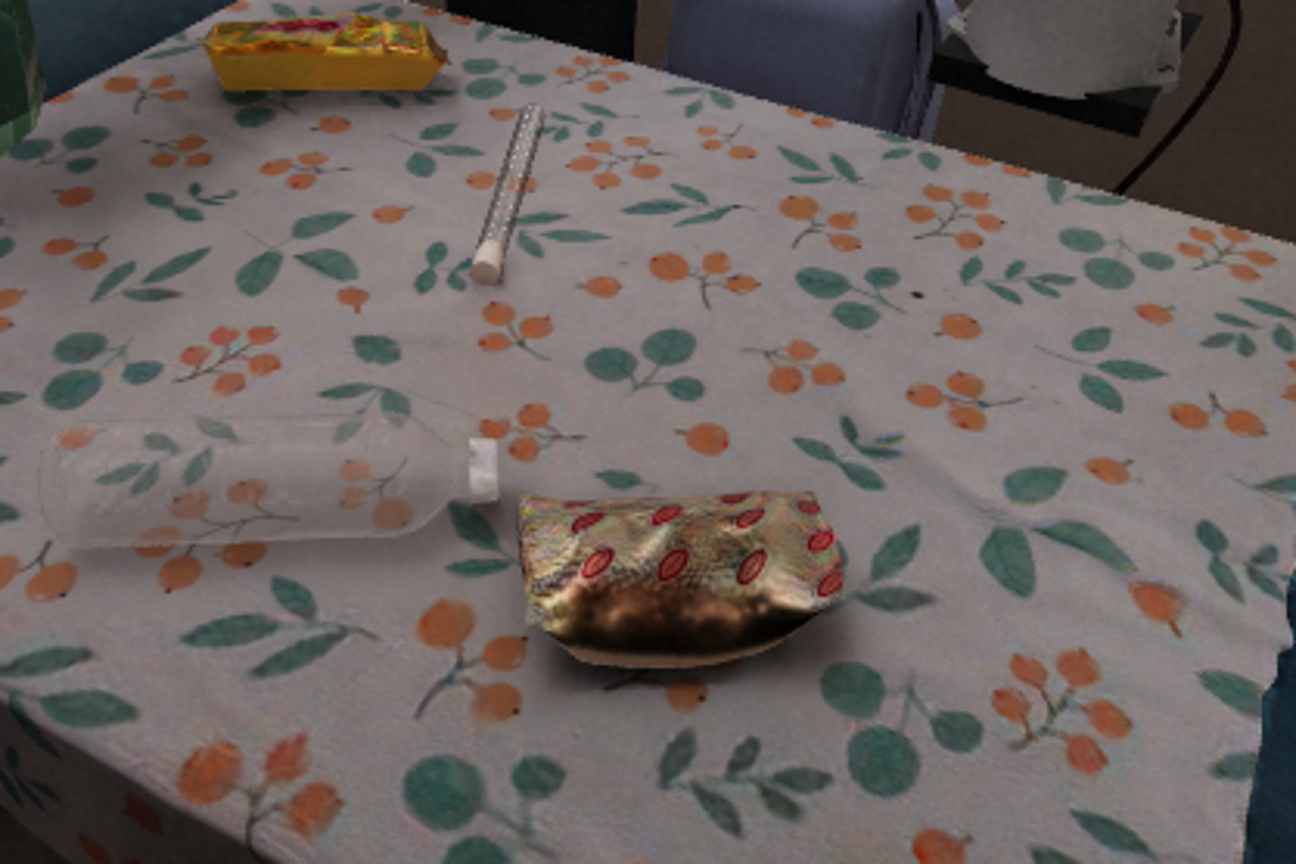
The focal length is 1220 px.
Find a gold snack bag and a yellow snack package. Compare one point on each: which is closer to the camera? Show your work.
Gold snack bag: pixel (595, 576), depth ≈ 54.6 cm
Yellow snack package: pixel (368, 51), depth ≈ 91.4 cm
Compare the depths: 54.6 < 91.4
Closer: gold snack bag
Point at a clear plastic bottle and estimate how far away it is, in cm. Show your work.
Location: (371, 492)
Opposite edges: (37, 485), (468, 471)
Span in pixels = √((468 - 37)² + (485 - 471)²) = 431 px
Actual span ≈ 20.0 cm
Depth = focal length × actual span / span in pixels = 1220 × 20.0 / 431 = 56.6 cm
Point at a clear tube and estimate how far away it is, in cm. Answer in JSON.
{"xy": [508, 209], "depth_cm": 80.9}
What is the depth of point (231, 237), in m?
0.81
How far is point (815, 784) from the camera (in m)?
0.52
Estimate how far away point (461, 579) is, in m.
0.60
